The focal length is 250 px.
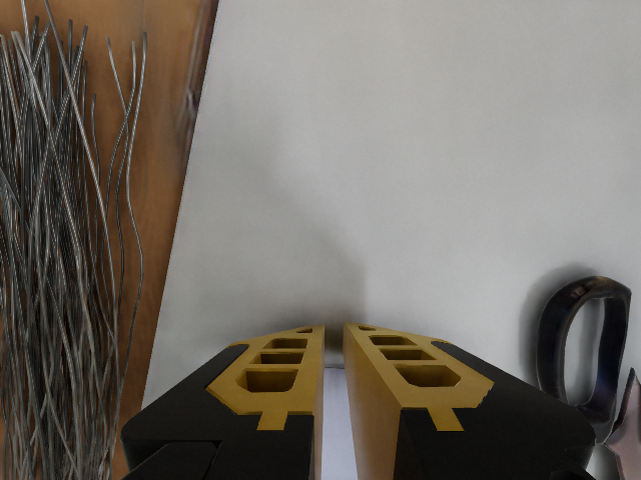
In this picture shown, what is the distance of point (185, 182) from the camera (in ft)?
0.28

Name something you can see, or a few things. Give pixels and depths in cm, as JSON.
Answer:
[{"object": "grey wires", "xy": [60, 320], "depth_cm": 9.1}, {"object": "grey wire", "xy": [50, 435], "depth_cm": 10.4}, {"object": "black handled scissors", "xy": [604, 399], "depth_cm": 9.8}]

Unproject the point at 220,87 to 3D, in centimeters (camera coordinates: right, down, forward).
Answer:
(-3.1, -4.8, 7.9)

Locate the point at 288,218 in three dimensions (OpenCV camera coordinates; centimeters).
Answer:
(-1.1, -0.7, 8.8)

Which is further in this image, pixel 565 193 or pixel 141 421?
pixel 565 193

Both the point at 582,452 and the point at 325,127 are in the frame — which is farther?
the point at 325,127

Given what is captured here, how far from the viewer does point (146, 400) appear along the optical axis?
0.342ft

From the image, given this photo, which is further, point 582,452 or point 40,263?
point 40,263

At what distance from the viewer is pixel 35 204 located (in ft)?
0.26

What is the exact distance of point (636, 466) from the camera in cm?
10.5

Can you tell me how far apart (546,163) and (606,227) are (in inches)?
1.33

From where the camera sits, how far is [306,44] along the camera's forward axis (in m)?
0.08

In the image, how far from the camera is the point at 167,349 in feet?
0.33

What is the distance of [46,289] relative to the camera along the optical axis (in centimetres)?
9.2

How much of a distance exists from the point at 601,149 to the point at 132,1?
0.519 feet

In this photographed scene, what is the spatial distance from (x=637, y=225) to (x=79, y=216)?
0.654 ft

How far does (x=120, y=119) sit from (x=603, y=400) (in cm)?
20.5

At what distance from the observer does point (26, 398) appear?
0.363 ft
